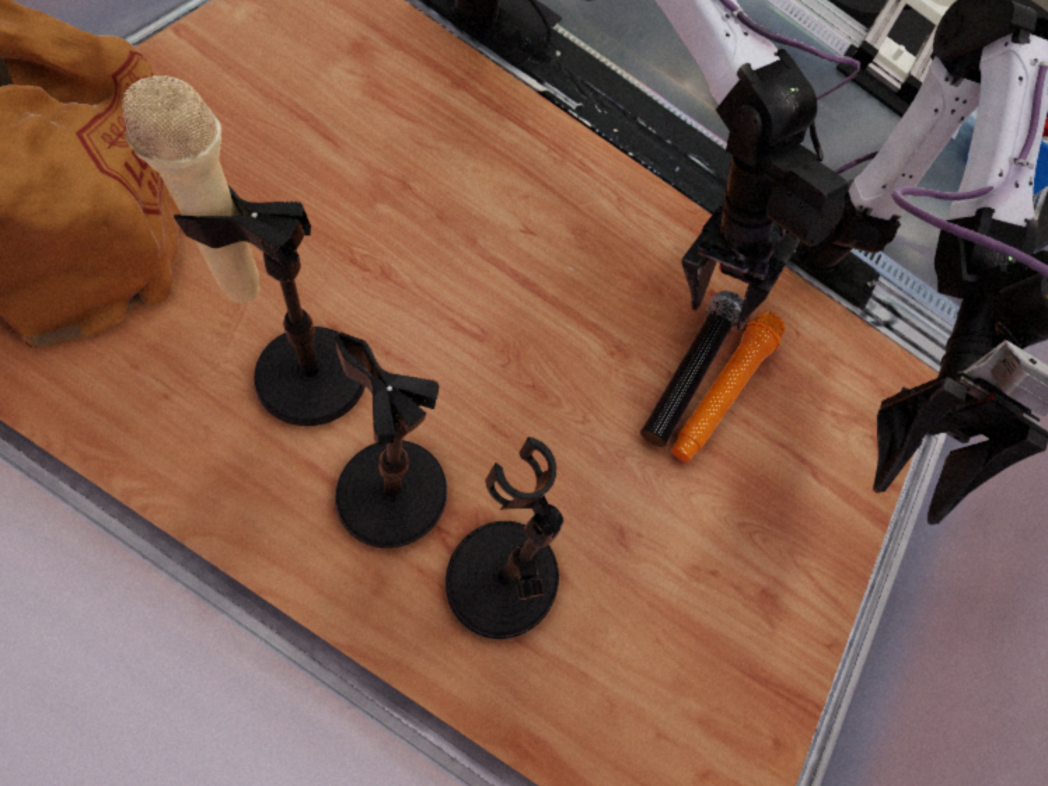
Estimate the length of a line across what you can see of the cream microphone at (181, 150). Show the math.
Real size ≈ 4.7 cm
Edge pixels: (156, 170), (219, 123)
Size in pixels = √((219 - 156)² + (170 - 123)²) = 79 px
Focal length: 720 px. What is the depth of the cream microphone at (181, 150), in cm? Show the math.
Depth = focal length · real size / size in pixels = 720 · 4.7 / 79 = 42.8 cm
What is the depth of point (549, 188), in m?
0.972
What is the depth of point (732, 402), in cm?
88.6
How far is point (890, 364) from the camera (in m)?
1.022
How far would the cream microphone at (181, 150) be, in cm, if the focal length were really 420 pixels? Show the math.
Depth = focal length · real size / size in pixels = 420 · 4.7 / 79 = 25.0 cm
